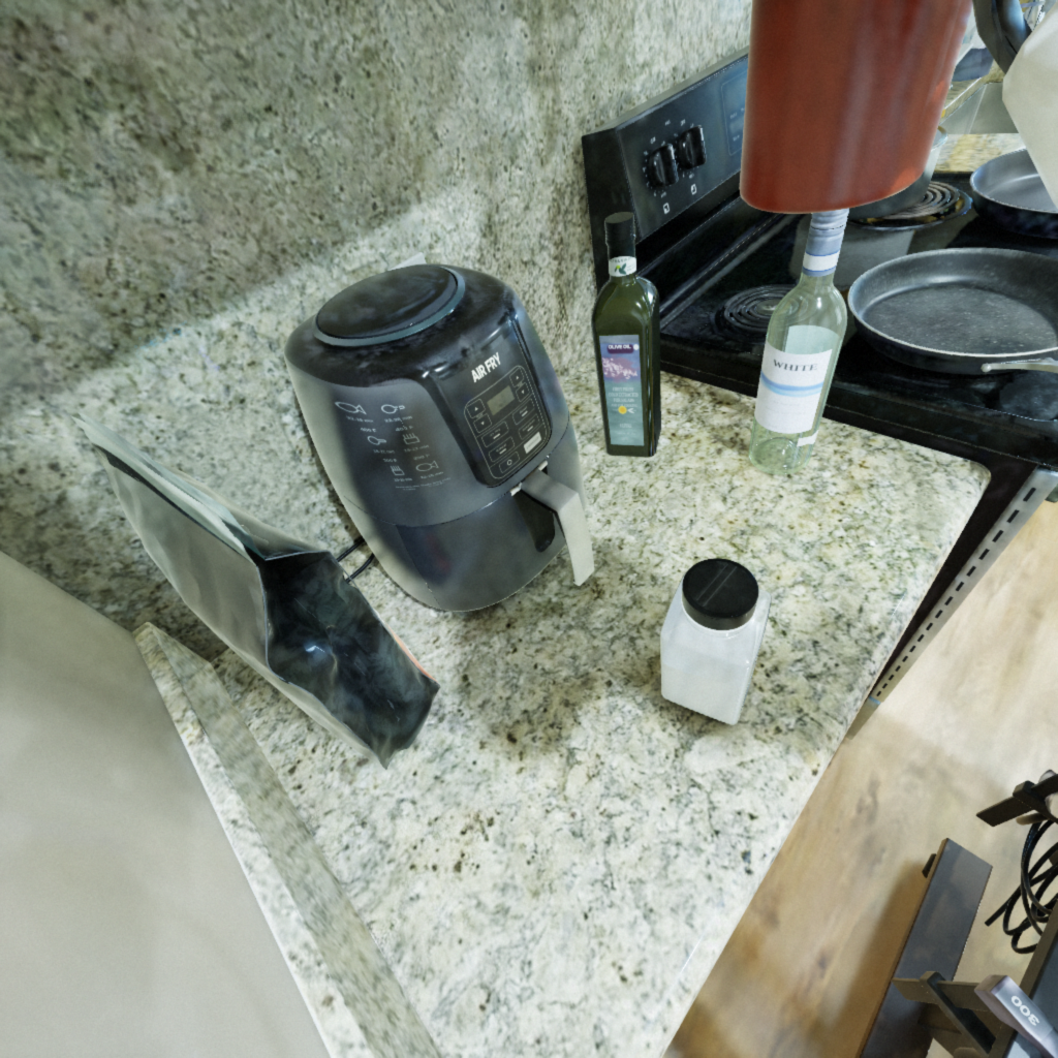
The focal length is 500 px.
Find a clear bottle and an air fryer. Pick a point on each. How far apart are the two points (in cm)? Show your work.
Clear bottle: at (782, 450), depth: about 62.5 cm
Air fryer: at (455, 358), depth: about 40.6 cm
Gap in the image plane: about 37.7 cm
Depth gap = 62.5 - 40.6 = 21.9 cm
Straight-line distance = sqrt(gap in the image plane^2 + depth gap^2) = sqrt(37.7^2 + 21.9^2) = 43.6 cm
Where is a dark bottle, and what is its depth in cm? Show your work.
Position in the image: (636, 348)
Edges: (624, 239), (627, 456)
Apparent size = sqrt((627 - 624)^2 + (456 - 239)^2) = 217 px
True size: about 28.0 cm
Distance from the camera = focal length * true size / apparent size = 500 * 28.0 / 217 = 64.5 cm
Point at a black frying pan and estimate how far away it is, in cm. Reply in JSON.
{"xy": [971, 313], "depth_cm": 69.0}
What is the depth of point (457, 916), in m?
0.419
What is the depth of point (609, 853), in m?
0.426
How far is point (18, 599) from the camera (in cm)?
41.3
